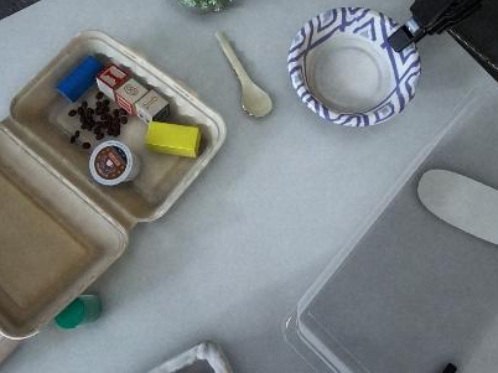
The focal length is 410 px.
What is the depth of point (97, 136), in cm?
50.9
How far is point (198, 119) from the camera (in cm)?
49.9
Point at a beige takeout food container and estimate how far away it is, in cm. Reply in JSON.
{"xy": [34, 224], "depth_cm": 43.5}
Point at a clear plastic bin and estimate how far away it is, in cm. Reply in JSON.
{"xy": [362, 330], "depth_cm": 44.2}
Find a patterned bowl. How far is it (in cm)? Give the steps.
Position in the image: (356, 86)
Edge pixels: (288, 66), (421, 66)
Span in pixels = 421 - 288 = 133 px
Physical span ≈ 15.0 cm
Depth = focal length · physical span / span in pixels = 410 · 15.0 / 133 = 46.2 cm
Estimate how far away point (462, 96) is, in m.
0.548
